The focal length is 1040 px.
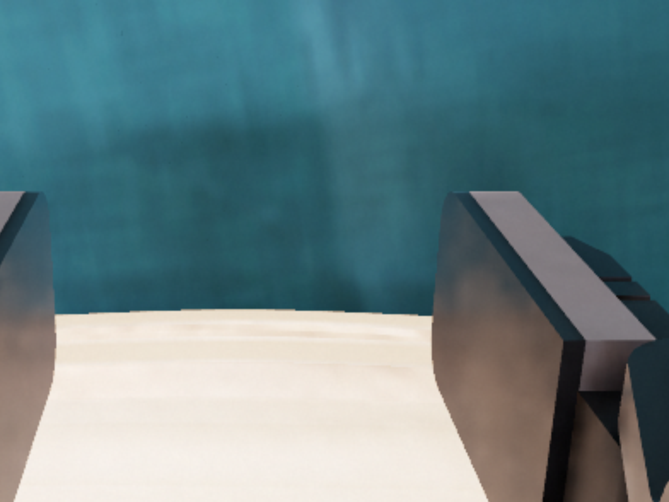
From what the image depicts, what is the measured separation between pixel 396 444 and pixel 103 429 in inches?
1.64

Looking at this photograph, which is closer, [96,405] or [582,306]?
[582,306]

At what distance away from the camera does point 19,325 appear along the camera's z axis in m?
0.092

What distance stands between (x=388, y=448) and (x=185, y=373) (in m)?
0.032

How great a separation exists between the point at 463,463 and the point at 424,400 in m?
0.014

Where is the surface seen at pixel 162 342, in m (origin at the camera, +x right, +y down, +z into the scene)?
(-0.023, 0.012, 0.139)

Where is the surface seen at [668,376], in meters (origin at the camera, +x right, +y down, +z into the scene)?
(0.021, 0.008, 0.069)

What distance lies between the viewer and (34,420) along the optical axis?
0.100m

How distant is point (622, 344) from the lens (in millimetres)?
76

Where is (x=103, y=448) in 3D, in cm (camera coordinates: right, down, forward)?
(-3.3, 2.8, 14.4)

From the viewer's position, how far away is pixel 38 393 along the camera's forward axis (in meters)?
0.101

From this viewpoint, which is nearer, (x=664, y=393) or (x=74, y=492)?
(x=664, y=393)

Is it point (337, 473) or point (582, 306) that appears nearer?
point (582, 306)

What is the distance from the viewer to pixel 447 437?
0.151 m

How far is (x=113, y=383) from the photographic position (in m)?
0.136

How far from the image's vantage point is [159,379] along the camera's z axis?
0.448ft

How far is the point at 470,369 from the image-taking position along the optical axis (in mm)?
100

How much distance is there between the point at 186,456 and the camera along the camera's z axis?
0.145m

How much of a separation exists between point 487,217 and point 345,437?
5.9 centimetres

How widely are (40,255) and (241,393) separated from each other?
0.045 meters
